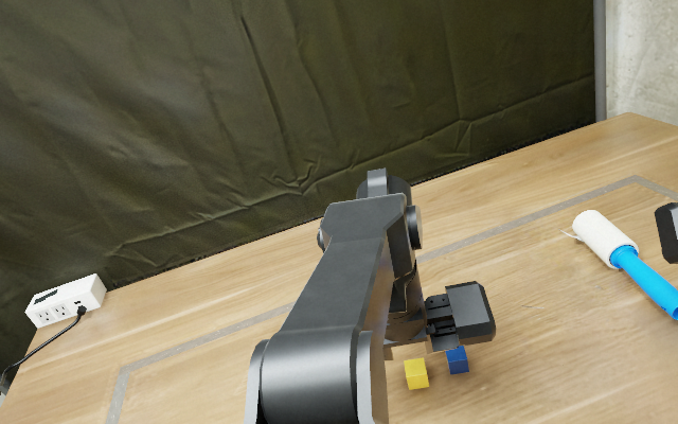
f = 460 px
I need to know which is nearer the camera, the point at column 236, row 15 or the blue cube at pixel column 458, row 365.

The blue cube at pixel column 458, row 365.

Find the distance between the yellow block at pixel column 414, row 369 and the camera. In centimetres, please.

60.1cm.

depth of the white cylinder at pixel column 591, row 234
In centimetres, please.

72.2cm.

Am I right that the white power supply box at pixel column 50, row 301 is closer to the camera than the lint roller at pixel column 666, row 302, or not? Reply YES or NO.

NO.

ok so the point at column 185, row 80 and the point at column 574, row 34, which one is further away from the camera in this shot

The point at column 574, row 34.

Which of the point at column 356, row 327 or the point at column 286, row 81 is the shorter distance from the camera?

The point at column 356, row 327.

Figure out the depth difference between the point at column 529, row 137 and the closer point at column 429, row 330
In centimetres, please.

67.0cm.

